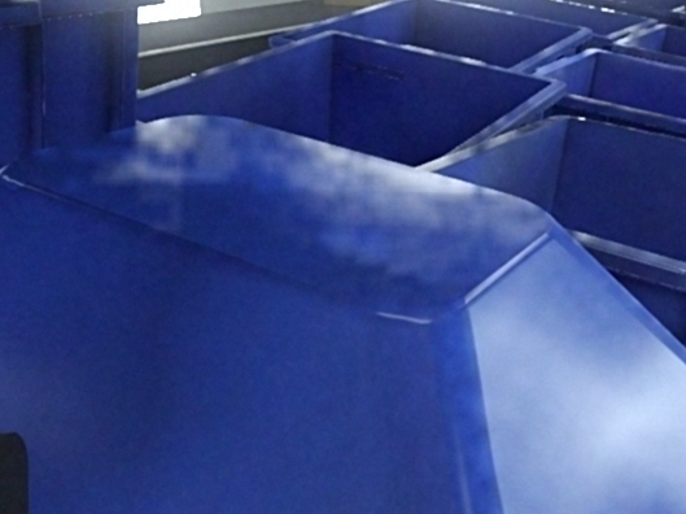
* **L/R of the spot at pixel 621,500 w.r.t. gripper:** Right
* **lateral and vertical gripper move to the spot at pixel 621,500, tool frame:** Right: 3.1 inches / down: 3.2 inches
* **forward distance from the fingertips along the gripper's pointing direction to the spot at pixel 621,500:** 9.2 inches
